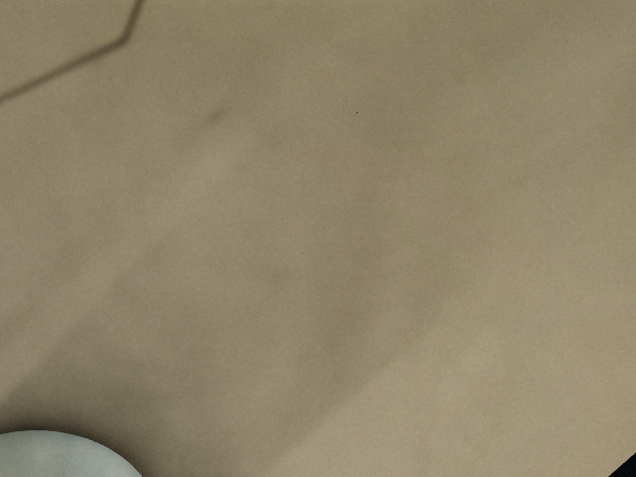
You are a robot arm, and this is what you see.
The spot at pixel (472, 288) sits 11.9 inches from the camera.
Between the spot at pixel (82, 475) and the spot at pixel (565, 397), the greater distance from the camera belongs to the spot at pixel (565, 397).
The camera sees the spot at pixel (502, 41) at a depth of 10.8 inches.
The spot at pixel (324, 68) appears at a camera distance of 10.6 inches.
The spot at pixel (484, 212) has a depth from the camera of 11.5 inches.
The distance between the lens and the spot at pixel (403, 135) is 11.0 inches.
